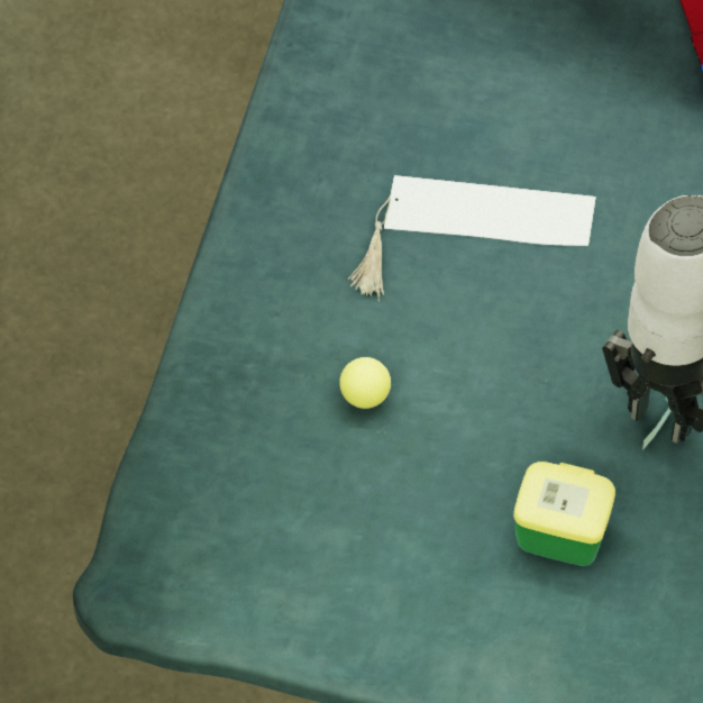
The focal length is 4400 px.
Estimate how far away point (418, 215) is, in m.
4.493
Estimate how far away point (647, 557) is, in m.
4.282
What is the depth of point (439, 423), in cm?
435.4
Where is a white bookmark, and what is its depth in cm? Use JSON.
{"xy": [425, 213], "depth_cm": 449.4}
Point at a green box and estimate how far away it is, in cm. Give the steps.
Pixel: (562, 516)
Endpoints: (516, 500), (607, 523)
Size in pixels = √((607 - 516)² + (523 - 500)²) = 94 px
Real size ≈ 9.0 cm
Distance from the camera = focal length · real size / size in pixels = 4400 · 9.0 / 94 = 421.3 cm
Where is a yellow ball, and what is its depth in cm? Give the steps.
Pixel: (370, 380)
Endpoints: (365, 357), (365, 408)
Size in pixels = 408 - 357 = 51 px
Real size ≈ 5.1 cm
Distance from the camera = focal length · real size / size in pixels = 4400 · 5.1 / 51 = 440.0 cm
